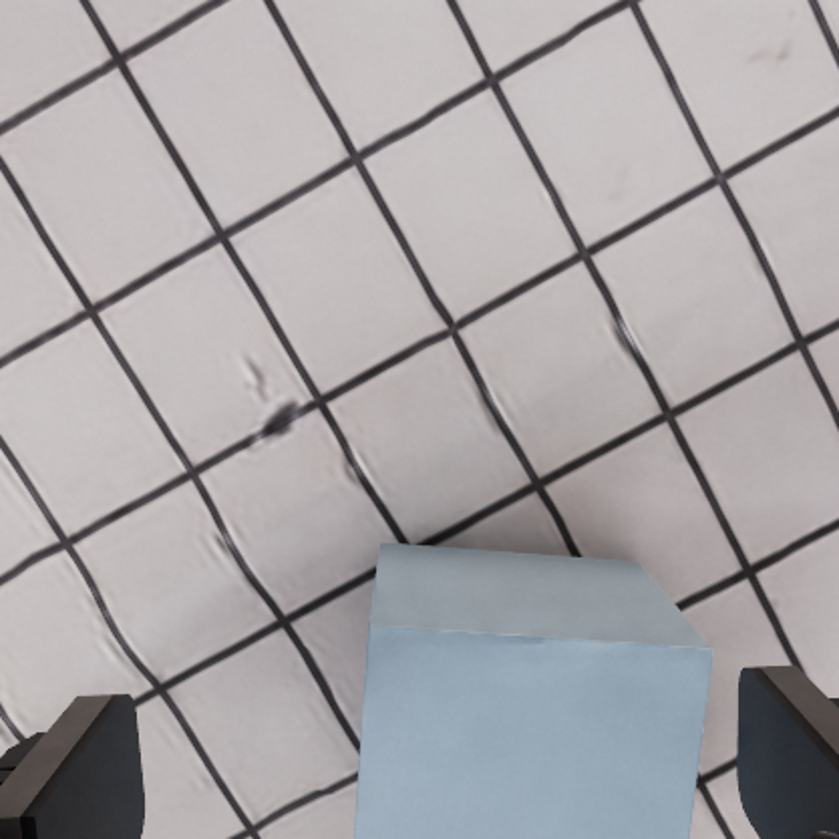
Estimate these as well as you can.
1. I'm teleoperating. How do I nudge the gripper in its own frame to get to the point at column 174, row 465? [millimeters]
Measured from the fingertips in the tool frame, the point at column 174, row 465 lies 67 mm left, 19 mm up and 120 mm forward.
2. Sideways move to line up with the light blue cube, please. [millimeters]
26 mm right to line up with the light blue cube.
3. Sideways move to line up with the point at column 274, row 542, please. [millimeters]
41 mm left to line up with the point at column 274, row 542.
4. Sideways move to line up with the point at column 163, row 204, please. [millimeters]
66 mm left to line up with the point at column 163, row 204.
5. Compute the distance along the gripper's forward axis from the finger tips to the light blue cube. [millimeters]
Approximately 52 mm.
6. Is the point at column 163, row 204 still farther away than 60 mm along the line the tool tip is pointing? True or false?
true
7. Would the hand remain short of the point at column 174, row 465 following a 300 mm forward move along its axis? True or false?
false
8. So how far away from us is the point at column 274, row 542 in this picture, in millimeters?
About 268 mm from the camera.
